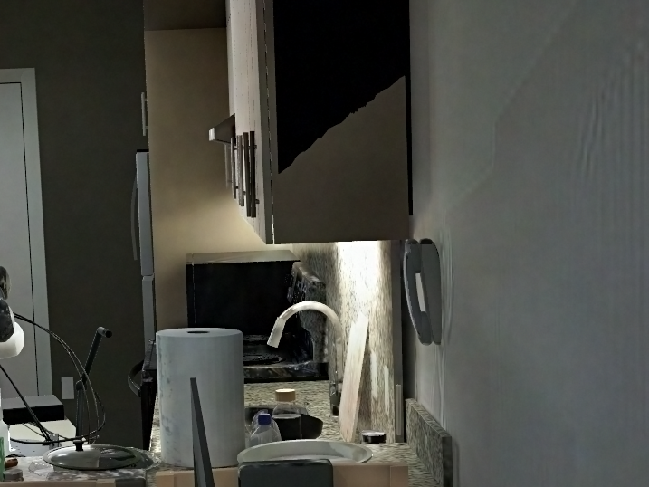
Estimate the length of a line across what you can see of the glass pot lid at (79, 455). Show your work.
Real size: about 20.0 cm
Opposite edges: (43, 455), (140, 455)
Size in the image = 140 - 43 = 97 px
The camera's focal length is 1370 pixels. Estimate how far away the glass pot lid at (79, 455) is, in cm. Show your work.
Distance = focal length * real size / size in the image = 1370 * 20.0 / 97 = 282.5 cm
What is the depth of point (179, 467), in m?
2.99
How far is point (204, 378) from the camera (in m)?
2.93
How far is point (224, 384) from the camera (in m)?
2.94
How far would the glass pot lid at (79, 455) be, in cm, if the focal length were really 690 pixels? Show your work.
Distance = focal length * real size / size in the image = 690 * 20.0 / 97 = 142.3 cm
